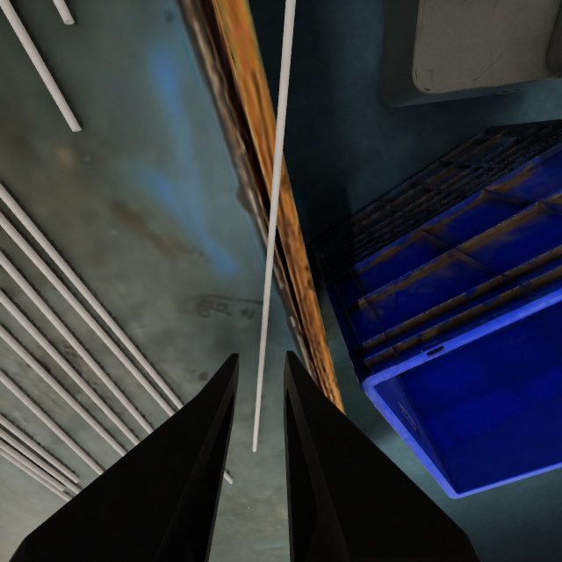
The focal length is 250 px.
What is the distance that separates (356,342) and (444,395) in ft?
1.539

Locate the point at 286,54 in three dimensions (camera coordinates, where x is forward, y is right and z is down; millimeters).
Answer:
(67, 2, -60)

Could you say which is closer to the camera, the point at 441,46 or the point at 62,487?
the point at 62,487

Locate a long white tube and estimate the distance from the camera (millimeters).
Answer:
(289, 15), 64 millimeters

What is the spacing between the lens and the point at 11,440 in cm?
14.2

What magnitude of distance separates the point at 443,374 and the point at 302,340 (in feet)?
2.740

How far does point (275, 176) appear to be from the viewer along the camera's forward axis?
81mm

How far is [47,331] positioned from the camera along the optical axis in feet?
0.364

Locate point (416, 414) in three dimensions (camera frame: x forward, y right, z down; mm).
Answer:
(718, 386, 378)

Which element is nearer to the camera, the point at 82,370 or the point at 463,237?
the point at 82,370

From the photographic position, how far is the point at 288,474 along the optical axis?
0.276 feet

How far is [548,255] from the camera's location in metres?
0.366

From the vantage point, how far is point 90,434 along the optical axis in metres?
0.145

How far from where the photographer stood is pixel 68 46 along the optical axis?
68 mm

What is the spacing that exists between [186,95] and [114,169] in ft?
0.108

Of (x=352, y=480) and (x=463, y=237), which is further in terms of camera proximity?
(x=463, y=237)

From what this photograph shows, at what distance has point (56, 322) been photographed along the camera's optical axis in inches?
4.16

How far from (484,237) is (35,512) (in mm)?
684
